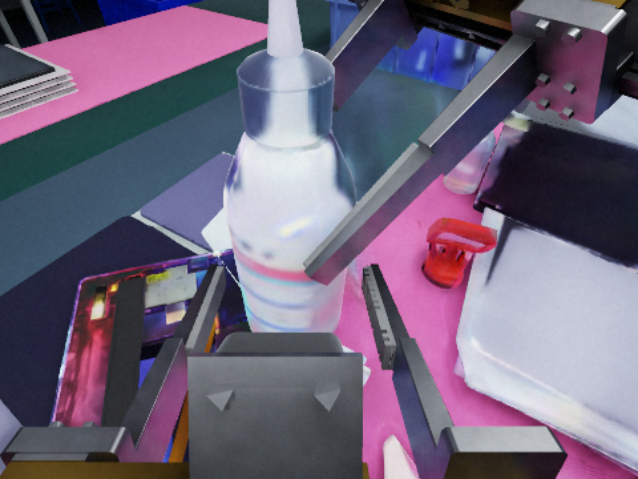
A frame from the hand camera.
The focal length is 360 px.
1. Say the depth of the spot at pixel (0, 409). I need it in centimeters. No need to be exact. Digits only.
24
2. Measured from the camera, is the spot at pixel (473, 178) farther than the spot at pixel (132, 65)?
no
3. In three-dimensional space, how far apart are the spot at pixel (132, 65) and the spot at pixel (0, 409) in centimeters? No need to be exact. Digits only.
84
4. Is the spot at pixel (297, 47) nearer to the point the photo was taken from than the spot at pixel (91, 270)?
yes
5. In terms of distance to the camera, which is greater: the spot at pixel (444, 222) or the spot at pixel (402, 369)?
spot at pixel (444, 222)
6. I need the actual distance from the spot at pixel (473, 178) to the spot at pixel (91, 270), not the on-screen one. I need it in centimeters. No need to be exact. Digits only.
47
